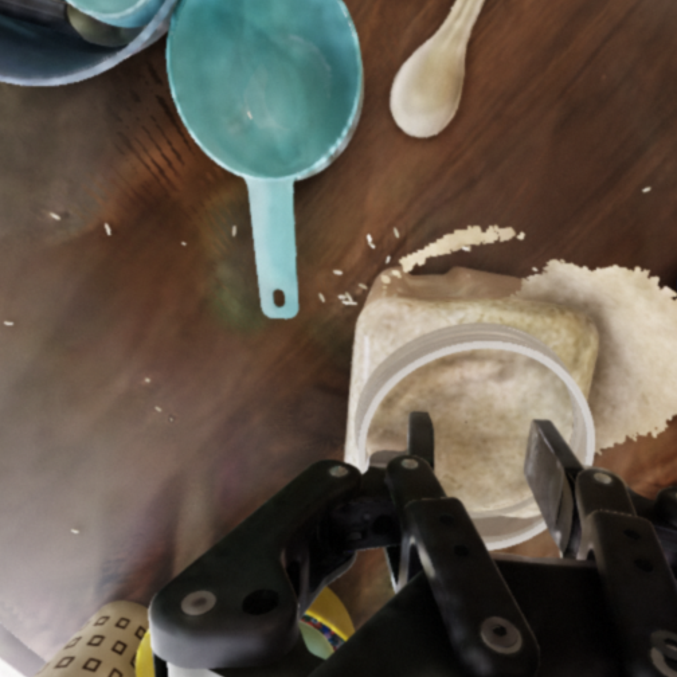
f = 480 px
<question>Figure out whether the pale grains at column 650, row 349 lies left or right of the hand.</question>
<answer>Right</answer>
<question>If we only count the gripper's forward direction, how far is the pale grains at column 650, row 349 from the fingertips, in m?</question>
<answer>0.021 meters</answer>
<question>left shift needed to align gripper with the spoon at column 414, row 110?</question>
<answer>Yep</answer>
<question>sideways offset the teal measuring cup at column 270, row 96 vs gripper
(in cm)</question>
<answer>Left: 10.3 centimeters</answer>
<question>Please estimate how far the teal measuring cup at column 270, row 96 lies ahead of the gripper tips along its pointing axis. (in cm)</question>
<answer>15.1 centimeters</answer>
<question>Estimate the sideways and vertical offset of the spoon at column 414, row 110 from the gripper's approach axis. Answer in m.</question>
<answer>Left: 0.023 meters, then up: 0.132 meters</answer>
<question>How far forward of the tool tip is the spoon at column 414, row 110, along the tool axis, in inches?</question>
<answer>5.9 inches</answer>
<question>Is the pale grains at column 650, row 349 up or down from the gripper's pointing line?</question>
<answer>Up</answer>
